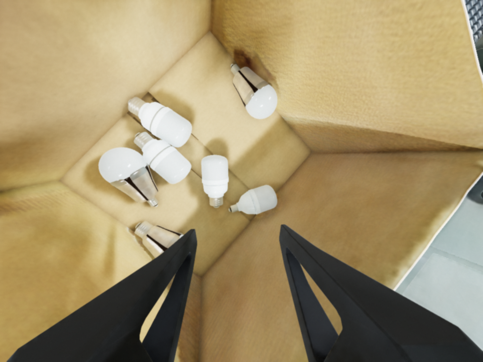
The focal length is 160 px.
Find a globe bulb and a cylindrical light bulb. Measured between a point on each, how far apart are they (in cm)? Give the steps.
Globe bulb: at (252, 93), depth ≈ 25.8 cm
Cylindrical light bulb: at (173, 124), depth ≈ 23.6 cm
Offset across the image ≈ 13.5 cm
Depth offset = 25.8 − 23.6 = 2.2 cm
Total distance = √(offset across the image² + depth offset²) = √(13.5² + 2.2²) = 13.7 cm
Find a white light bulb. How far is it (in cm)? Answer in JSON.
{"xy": [212, 170], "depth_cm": 26.2}
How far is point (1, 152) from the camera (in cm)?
14.8
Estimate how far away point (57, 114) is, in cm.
16.1
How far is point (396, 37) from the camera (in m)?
0.13
